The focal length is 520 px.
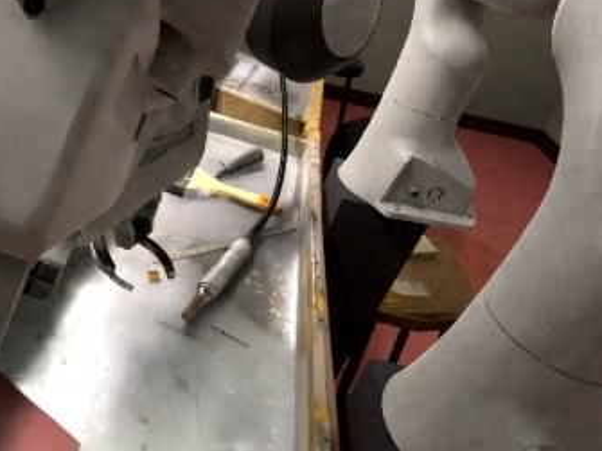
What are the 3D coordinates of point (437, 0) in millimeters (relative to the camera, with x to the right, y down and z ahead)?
(165, -279, 719)

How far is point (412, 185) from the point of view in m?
0.791

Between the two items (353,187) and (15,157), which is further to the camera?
(353,187)

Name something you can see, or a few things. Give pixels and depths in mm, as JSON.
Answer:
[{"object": "dark red rectangular slab", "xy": [22, 448], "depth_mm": 367}]

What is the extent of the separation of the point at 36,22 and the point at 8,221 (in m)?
0.039

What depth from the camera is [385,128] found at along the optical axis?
30.58 inches

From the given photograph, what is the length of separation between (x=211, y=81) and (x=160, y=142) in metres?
0.085

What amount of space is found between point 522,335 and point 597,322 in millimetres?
44

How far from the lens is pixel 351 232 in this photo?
82.7 cm

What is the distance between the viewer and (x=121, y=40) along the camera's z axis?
0.105 meters

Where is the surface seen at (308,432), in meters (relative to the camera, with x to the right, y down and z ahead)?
(0.005, 0.187, 0.455)

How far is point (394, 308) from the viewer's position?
1.079m

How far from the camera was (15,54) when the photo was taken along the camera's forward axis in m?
0.096

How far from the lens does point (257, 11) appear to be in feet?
1.156

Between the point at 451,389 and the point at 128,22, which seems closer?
the point at 128,22

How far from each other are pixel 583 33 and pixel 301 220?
1.667ft

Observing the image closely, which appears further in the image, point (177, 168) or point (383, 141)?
point (383, 141)

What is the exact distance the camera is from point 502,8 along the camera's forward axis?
0.669m
